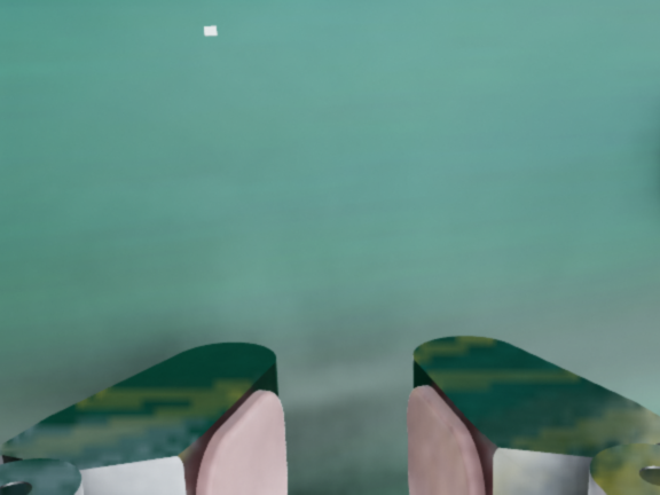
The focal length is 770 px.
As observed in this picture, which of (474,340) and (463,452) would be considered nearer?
(463,452)

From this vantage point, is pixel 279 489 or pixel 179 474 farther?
pixel 279 489

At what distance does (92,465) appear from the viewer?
110mm

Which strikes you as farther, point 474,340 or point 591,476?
point 474,340

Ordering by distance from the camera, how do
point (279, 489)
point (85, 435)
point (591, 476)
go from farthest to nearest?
point (279, 489) → point (85, 435) → point (591, 476)

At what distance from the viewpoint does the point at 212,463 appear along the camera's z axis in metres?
0.117

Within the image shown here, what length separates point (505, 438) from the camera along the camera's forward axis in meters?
0.112

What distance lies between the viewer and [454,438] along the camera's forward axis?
0.389 ft

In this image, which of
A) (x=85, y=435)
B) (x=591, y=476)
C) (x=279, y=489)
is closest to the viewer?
(x=591, y=476)

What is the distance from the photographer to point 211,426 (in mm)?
120

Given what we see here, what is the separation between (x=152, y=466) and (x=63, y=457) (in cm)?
1.3

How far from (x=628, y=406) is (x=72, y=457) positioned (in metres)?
0.086

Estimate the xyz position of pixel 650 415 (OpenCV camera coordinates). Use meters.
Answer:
(0.050, 0.026, 0.117)

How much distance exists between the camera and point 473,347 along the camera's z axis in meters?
0.148

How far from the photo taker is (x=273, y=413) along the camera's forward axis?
13.8 centimetres

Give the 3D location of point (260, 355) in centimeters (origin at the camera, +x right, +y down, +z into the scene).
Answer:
(-1.3, 2.1, 14.9)

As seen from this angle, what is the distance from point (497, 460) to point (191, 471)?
0.045 meters

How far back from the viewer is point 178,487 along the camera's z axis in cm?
11.3

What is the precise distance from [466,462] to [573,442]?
0.052 ft

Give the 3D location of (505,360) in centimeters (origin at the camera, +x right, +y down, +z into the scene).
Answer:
(3.3, 2.1, 14.1)

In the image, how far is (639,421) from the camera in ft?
0.379

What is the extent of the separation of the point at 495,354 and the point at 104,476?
0.240 feet
